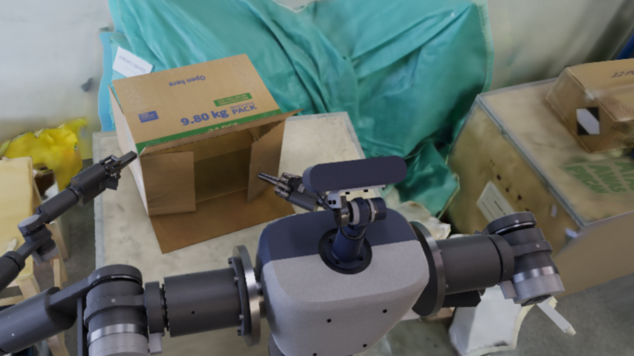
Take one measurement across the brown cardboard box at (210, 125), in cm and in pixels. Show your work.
True size ≈ 53.9 cm
Edges: (192, 64), (241, 229)
Size in pixels = √((241 − 192)² + (229 − 64)²) = 172 px
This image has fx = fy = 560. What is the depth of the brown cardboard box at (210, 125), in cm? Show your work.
Distance = focal length × true size / size in pixels = 560 × 53.9 / 172 = 175.5 cm
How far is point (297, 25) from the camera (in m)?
2.20
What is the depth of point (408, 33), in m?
2.14
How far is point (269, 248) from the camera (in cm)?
94.0
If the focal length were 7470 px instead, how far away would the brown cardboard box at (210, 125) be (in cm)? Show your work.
Distance = focal length × true size / size in pixels = 7470 × 53.9 / 172 = 2340.9 cm
